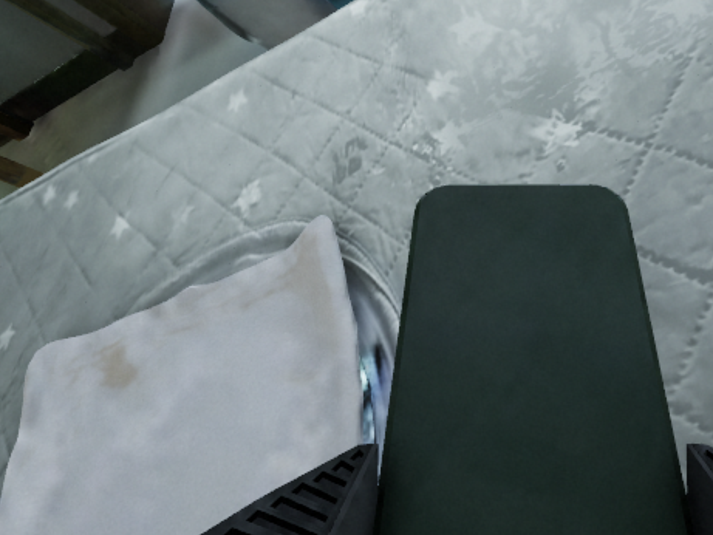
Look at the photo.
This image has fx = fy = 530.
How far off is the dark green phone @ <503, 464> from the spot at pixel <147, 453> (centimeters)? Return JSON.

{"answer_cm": 29.3}

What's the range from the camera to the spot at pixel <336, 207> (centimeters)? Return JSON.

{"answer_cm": 35.3}

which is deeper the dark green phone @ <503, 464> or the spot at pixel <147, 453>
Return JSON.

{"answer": "spot at pixel <147, 453>"}

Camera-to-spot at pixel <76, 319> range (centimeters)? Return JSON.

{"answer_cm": 50.1}

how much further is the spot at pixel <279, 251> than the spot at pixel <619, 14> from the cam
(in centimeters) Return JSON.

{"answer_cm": 12.0}

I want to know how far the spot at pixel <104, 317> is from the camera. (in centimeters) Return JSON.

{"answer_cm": 47.6}

